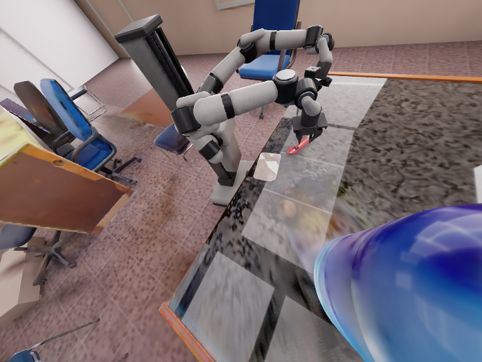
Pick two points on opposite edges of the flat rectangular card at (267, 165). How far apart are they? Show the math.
Physical span ≈ 10.2 cm
Opposite edges: (257, 163), (278, 168)
Span in the image = √((278 − 257)² + (168 − 163)²) = 22 px
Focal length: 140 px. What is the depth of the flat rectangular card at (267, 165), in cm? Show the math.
Distance from the camera = focal length × physical span / span in the image = 140 × 10.2 / 22 = 64.9 cm
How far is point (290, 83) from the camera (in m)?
0.341
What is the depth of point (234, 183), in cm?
129.5
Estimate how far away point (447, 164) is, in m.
0.495
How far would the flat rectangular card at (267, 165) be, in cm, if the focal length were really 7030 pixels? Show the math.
Distance from the camera = focal length × physical span / span in the image = 7030 × 10.2 / 22 = 3259.4 cm
